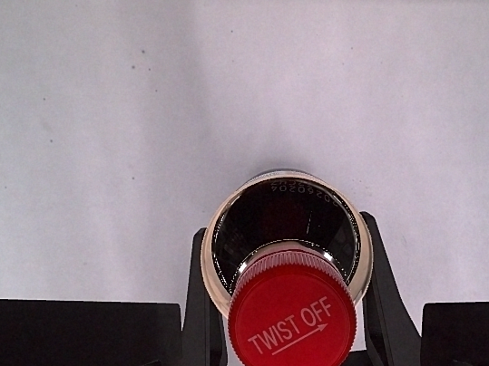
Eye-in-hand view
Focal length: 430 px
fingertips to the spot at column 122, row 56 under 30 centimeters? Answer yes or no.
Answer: yes
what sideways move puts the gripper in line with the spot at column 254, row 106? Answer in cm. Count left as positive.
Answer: +2
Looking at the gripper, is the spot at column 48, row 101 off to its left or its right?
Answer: left
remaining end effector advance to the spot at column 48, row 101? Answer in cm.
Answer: 16
